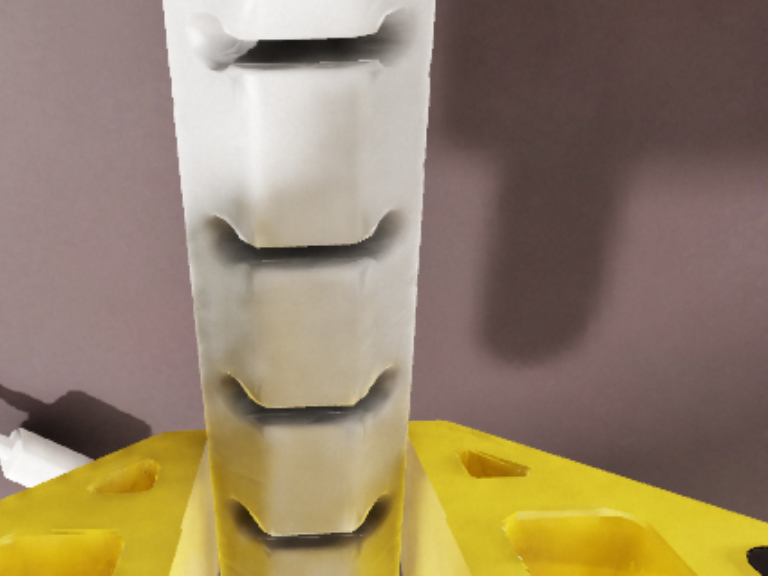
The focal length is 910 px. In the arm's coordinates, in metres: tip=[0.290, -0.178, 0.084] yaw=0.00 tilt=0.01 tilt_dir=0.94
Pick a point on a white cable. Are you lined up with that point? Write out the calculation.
White cable: pixel (37, 457)
Spot straight below the gripper: (288, 172)
Error right in the picture ~ -0.047 m
Error up in the picture ~ -0.050 m
Picture right, in the arm's axes = (cos(yaw), sin(yaw)) = (cos(0.00), sin(0.00)) = (1.000, 0.000)
Picture up, in the arm's axes = (-sin(yaw), cos(yaw)) = (0.000, 1.000)
Move = error right * picture right + error up * picture up = -0.047 * (1.000, 0.000) + (-0.050) * (0.000, 1.000) = (-0.047, -0.050) m
Goal = tip + move = (0.290, -0.178) + (-0.047, -0.050) = (0.243, -0.228) m
Distance to move = sqrt((-0.047)**2 + (-0.050)**2) = 0.069 m
Lined up (within 0.02 m)? 0.069 >= 0.02, so no
